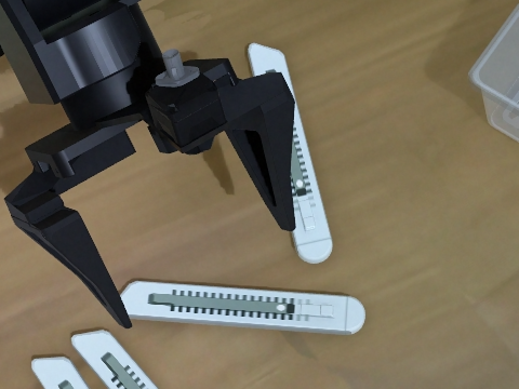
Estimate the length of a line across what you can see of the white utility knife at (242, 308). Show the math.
Real size ≈ 2.4 cm
Endpoints: (241, 327), (244, 288)
Size in the image = √((244 - 241)² + (327 - 288)²) = 39 px
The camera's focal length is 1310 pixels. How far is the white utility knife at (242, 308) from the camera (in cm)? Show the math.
Depth = focal length · real size / size in the image = 1310 · 2.4 / 39 = 80.6 cm
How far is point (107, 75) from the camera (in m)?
0.62
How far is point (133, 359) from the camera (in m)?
0.79
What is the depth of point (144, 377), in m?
0.79
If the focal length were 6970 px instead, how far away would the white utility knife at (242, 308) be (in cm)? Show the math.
Depth = focal length · real size / size in the image = 6970 · 2.4 / 39 = 428.9 cm
